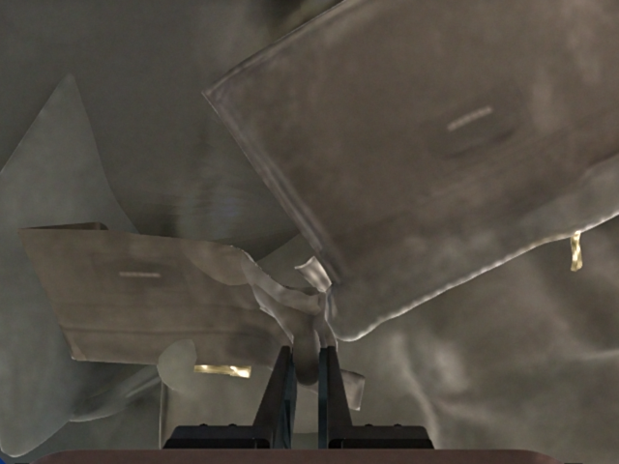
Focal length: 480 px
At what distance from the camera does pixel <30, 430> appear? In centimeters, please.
28.2 cm
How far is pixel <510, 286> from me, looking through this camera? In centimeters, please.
25.0 cm
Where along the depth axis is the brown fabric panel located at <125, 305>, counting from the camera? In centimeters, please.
24.4 cm
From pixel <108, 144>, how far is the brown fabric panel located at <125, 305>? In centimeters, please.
9.1 cm
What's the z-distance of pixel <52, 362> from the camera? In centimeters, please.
27.9 cm
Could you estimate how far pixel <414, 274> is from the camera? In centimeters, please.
23.6 cm
